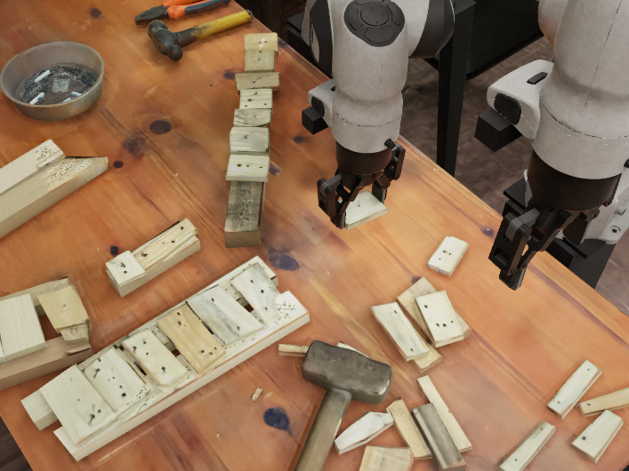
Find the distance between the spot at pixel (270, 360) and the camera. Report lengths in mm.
1074 millimeters
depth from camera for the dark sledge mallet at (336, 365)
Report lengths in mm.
1015 millimeters
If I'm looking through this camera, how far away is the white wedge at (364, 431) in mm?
997 millimeters
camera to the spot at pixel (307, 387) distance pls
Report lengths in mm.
1047 millimeters
